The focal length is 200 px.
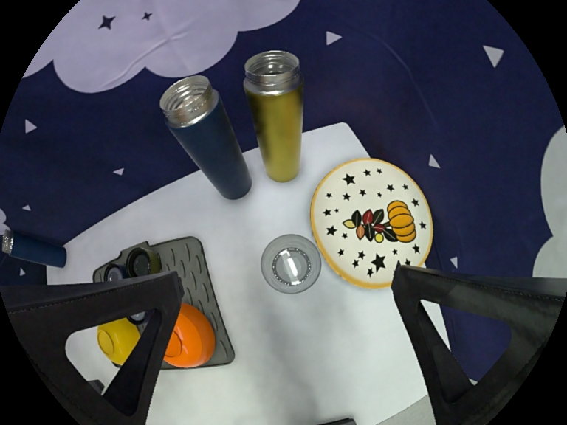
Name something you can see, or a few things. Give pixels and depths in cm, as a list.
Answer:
- glass container (290, 261): 30.4 cm
- cream star plate (354, 229): 31.7 cm
- gold thermos (271, 123): 21.0 cm
- navy thermos (209, 132): 18.6 cm

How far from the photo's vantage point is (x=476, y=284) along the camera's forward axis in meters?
0.03

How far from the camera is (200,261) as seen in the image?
31.5 cm

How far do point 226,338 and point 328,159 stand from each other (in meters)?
0.36

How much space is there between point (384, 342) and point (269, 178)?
35.0cm

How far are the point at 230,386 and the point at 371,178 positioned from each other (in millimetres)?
443

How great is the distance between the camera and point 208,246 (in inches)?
12.79

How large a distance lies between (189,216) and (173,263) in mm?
90

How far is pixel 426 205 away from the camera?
0.30 m

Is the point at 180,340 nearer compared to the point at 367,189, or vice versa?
the point at 180,340

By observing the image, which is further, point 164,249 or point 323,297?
point 164,249

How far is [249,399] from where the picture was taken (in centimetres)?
23.6

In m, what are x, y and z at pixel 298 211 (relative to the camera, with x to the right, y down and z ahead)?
(0.025, -0.002, 0.337)

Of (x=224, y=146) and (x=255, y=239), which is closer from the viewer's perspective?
(x=224, y=146)

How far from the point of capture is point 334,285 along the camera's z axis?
0.971ft

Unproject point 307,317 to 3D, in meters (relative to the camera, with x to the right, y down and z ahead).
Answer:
(0.037, 0.162, 0.282)

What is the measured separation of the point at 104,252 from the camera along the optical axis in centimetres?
32.8

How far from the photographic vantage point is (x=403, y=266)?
0.07 metres
